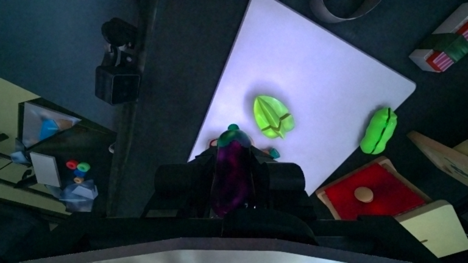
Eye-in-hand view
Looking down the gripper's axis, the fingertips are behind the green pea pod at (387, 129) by 81 millimetres.
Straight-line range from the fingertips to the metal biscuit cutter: 229 millimetres.
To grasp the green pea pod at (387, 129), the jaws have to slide right.
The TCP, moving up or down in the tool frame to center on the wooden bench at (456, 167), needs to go 55 millimetres down.
